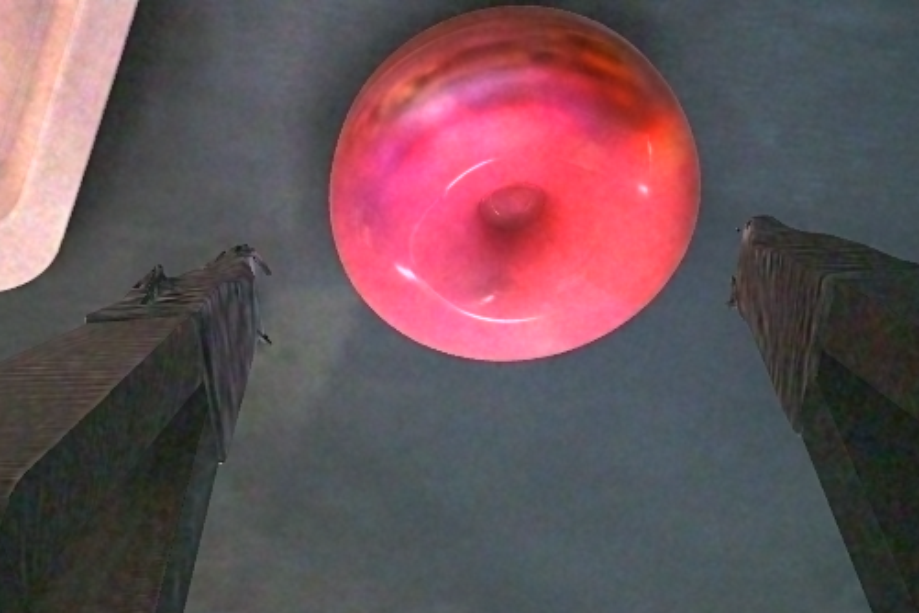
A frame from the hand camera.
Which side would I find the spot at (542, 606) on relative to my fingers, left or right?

Right.

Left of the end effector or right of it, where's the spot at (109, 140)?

Left.

